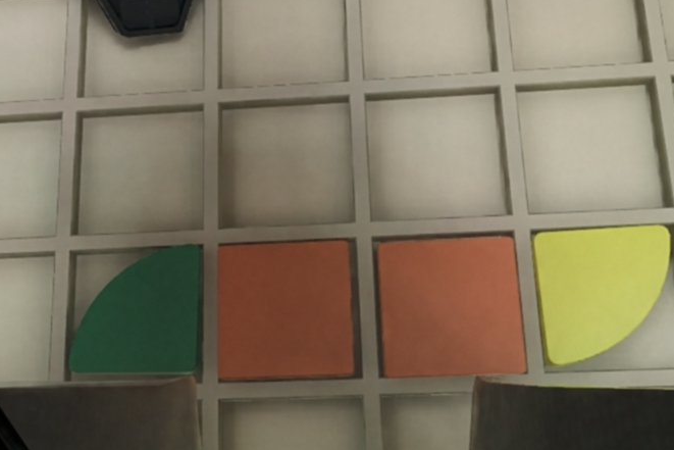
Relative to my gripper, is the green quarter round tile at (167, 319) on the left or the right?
Left for the green quarter round tile at (167, 319).
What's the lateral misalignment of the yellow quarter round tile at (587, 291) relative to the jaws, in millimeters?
49 millimeters to the right.
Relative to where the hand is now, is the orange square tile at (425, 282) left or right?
The answer is right.
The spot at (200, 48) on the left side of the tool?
yes
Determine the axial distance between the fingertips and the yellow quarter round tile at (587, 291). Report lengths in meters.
0.052 meters from the fingertips.
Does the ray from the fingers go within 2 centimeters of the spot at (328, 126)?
no
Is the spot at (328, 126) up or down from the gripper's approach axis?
It's up in the gripper's frame.
